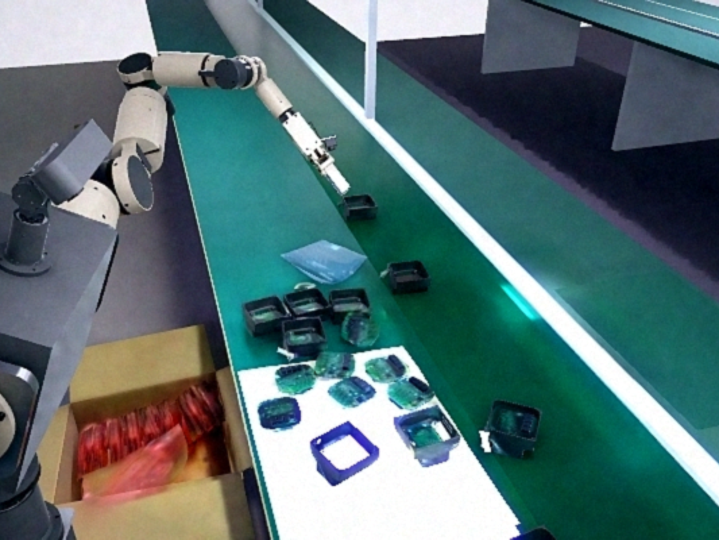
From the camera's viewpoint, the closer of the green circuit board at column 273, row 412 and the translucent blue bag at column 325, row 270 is the green circuit board.
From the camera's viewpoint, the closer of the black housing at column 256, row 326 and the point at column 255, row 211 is the black housing at column 256, row 326.
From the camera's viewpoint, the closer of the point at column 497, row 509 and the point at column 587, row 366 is the point at column 497, row 509.
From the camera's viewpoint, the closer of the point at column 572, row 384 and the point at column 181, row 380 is the point at column 572, row 384.
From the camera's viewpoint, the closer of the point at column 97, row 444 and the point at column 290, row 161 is the point at column 97, row 444.
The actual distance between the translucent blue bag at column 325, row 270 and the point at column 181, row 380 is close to 2.0 ft.
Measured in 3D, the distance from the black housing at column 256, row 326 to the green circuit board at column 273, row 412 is 0.8 ft.
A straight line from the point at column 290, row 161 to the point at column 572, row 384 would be 4.5 ft long.
